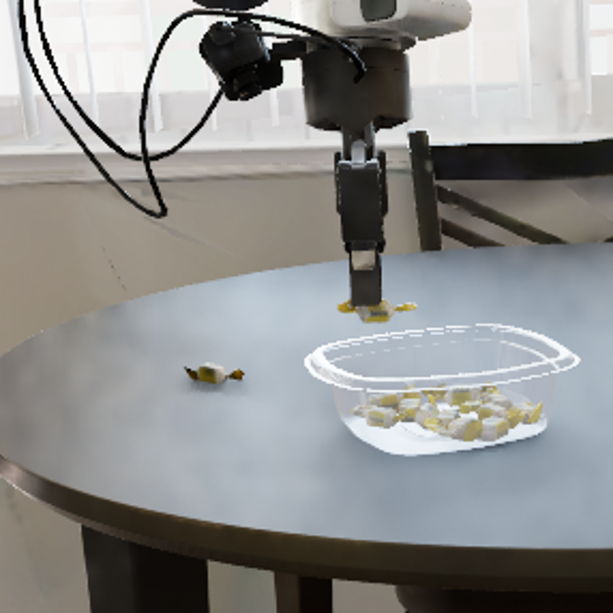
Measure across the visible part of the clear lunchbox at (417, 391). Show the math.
Real size ≈ 15.1 cm
Opposite edges: (335, 402), (554, 375)
Size in pixels = √((554 − 335)² + (402 − 375)²) = 221 px
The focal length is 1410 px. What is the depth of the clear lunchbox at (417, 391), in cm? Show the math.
Depth = focal length × real size / size in pixels = 1410 × 15.1 / 221 = 96.3 cm
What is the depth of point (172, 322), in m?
1.381
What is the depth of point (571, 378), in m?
1.118
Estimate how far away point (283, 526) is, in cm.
81.0
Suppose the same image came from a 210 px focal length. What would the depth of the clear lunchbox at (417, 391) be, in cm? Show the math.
Depth = focal length × real size / size in pixels = 210 × 15.1 / 221 = 14.3 cm
